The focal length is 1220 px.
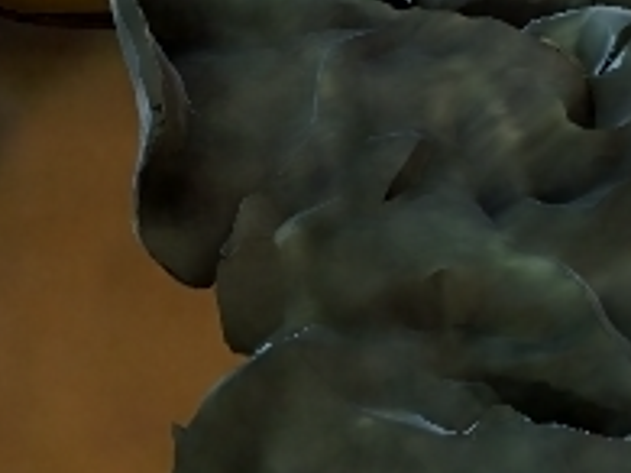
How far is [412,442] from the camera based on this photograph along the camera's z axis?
0.161 m

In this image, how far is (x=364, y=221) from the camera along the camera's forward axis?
0.192 meters

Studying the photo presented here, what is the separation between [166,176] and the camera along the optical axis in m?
0.209

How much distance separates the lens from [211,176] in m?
0.210

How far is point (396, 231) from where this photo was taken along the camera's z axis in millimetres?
188

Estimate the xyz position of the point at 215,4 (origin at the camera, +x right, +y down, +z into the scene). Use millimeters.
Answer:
(-20, -46, 237)

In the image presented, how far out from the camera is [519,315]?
0.583ft

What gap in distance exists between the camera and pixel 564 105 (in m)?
0.195

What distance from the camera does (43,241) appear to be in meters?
0.504

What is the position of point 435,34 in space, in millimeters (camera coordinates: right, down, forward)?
(21, -36, 215)

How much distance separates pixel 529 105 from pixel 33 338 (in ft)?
1.109

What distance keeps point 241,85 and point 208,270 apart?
0.039 m

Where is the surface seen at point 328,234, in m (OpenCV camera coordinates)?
(0.002, 0.000, 0.190)

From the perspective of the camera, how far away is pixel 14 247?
0.502m
